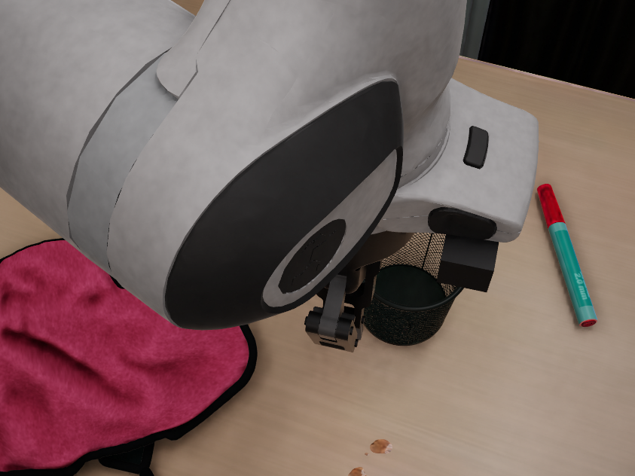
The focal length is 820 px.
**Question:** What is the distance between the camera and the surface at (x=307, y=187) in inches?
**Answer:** 9.9 inches

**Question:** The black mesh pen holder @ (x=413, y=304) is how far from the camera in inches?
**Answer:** 28.8 inches

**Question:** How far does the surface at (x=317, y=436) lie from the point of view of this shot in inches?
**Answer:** 26.6 inches

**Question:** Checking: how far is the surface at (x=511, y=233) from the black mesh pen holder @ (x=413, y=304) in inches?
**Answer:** 14.3 inches

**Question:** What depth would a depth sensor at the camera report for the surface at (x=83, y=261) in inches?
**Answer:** 29.4 inches

